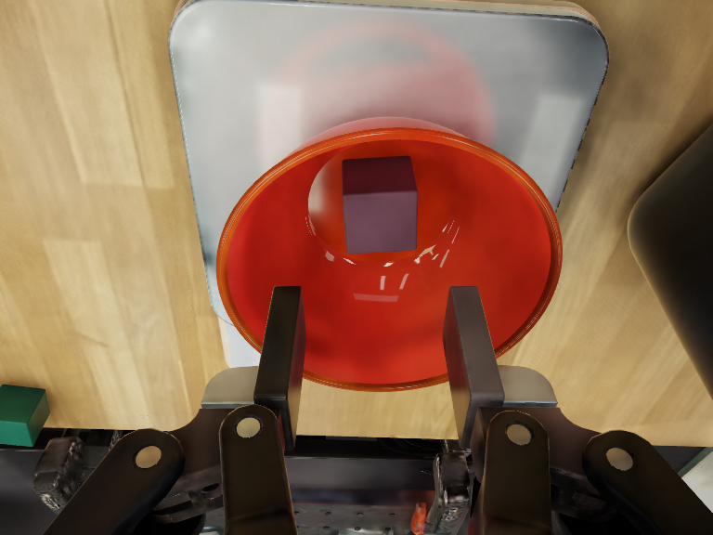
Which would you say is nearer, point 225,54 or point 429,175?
point 225,54

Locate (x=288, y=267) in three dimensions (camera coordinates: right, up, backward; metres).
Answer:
(-0.027, 0.000, -0.210)

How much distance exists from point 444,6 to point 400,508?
0.36 metres

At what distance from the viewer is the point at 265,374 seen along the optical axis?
4.57 inches

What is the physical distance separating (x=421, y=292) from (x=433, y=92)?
82mm

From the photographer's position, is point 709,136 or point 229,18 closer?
point 229,18

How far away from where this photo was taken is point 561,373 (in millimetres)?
328

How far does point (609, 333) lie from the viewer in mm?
305

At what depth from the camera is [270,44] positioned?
0.17 m

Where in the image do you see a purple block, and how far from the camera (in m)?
(393, 188), 0.176 m

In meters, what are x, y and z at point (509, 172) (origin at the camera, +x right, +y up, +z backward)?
(0.042, 0.026, -0.145)

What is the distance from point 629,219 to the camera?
23.9cm

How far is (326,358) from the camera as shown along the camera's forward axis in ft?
0.68

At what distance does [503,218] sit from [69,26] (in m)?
0.17

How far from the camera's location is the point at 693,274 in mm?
191

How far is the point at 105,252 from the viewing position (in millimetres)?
259

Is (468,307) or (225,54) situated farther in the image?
(225,54)

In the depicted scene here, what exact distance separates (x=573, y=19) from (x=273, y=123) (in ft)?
0.35
